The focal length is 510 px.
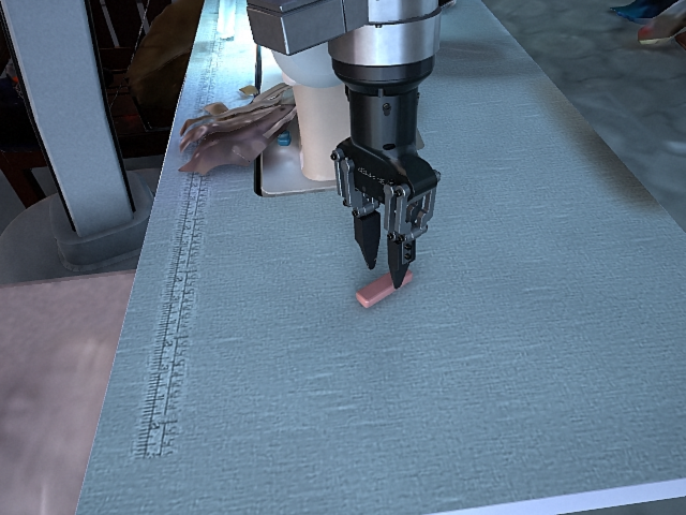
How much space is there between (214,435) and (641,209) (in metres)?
0.475

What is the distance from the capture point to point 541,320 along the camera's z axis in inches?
17.42

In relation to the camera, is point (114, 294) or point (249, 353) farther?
point (114, 294)

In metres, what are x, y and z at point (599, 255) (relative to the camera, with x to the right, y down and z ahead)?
(0.248, -0.002, 0.493)

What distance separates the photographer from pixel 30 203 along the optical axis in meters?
1.584

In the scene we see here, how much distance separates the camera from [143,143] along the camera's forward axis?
1455mm

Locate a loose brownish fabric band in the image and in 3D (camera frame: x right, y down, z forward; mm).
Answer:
(223,126), at (-155, -170, 661)

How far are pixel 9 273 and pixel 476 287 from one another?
111.6 cm

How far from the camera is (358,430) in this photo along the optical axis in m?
0.379

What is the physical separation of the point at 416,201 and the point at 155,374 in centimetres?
25.6

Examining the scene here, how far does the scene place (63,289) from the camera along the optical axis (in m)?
0.841

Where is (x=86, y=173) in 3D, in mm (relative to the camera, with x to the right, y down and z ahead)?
(-516, -169, 1026)

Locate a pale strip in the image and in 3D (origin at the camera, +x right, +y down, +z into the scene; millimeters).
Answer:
(227, 28), at (-207, -412, 918)

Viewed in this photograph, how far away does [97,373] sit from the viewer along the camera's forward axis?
0.720 metres

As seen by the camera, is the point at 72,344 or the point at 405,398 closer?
the point at 405,398

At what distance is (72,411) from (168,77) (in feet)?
2.967

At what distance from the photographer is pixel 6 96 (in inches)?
57.89

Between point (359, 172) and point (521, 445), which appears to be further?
point (359, 172)

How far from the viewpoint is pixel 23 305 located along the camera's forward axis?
2.689 ft
